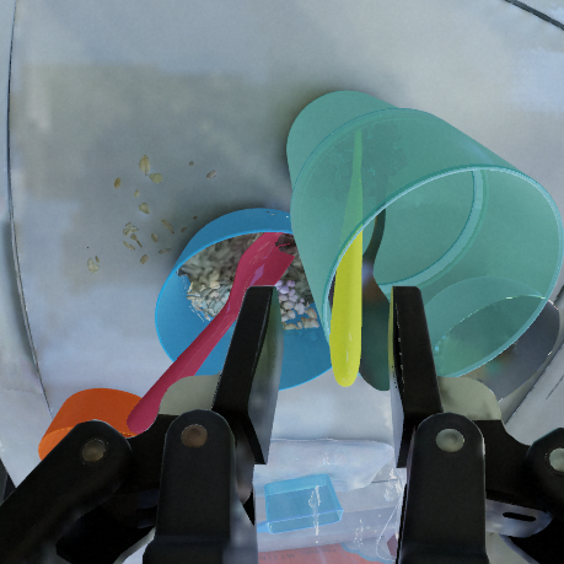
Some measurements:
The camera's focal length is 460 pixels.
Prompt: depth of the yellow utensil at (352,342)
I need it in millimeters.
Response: 108 mm

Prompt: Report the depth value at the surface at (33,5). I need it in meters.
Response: 0.183 m

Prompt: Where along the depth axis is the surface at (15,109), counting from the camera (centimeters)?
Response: 21.4 cm

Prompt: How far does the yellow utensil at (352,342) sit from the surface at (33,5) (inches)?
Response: 8.9 in

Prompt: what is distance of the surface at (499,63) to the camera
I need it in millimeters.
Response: 228 mm

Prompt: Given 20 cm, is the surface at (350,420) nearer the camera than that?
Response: no

